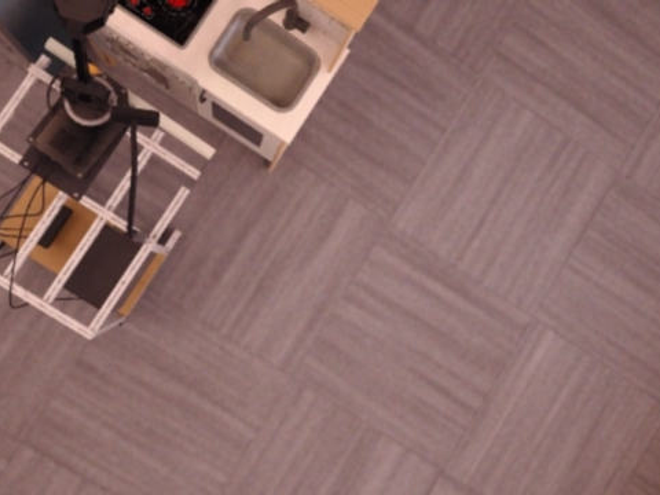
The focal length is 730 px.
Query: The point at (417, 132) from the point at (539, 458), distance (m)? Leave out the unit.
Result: 1.20
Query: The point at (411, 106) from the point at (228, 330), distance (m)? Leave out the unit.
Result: 0.98
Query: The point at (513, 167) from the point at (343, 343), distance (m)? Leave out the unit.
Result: 0.85
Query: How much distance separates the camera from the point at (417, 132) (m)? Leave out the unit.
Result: 2.49
